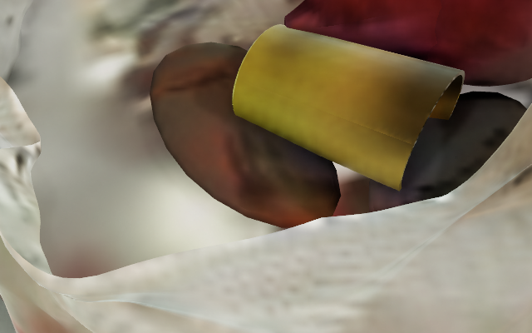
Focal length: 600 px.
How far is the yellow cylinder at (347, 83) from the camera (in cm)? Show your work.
Real size ~ 4.0 cm
Edges: (318, 154), (364, 45)
Size in pixels = sqrt((364 - 318)**2 + (154 - 45)**2) = 118 px
Depth = focal length * real size / size in pixels = 600 * 4.0 / 118 = 20.3 cm
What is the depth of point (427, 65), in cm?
19.5
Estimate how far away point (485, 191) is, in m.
0.161
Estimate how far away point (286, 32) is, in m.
0.212
